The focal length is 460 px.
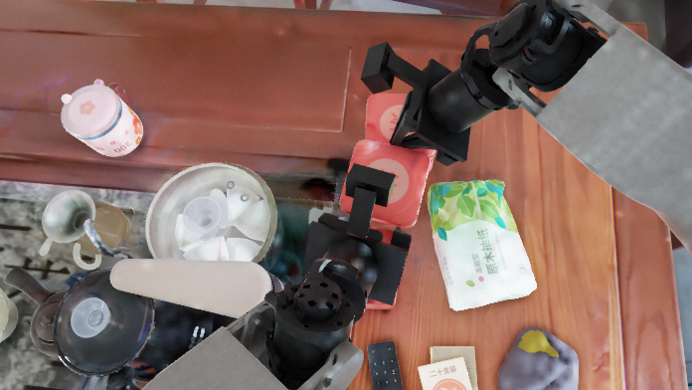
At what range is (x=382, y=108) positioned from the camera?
2.068ft

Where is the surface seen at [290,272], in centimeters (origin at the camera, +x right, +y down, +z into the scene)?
(-7.8, 11.0, 66.2)

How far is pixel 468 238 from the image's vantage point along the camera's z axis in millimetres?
554

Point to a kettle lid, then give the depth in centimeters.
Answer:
[122, 321], 50.9 centimeters

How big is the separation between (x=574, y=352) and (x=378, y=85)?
0.399 m

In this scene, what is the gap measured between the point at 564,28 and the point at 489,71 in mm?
96

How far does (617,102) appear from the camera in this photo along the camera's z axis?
0.341m

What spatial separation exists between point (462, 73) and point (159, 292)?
0.366 meters

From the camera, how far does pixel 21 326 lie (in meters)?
0.684

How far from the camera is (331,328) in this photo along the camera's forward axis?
1.105 ft

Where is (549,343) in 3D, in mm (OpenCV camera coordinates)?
(248, 181, 557)

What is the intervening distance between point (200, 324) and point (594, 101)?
0.524 m

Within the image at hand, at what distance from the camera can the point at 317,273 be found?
37.5 cm

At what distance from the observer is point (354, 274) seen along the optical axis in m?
0.401

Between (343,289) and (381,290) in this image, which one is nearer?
(343,289)

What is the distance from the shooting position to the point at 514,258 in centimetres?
55.0

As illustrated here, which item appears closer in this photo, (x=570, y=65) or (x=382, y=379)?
(x=570, y=65)

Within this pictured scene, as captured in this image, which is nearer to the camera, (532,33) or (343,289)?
(532,33)
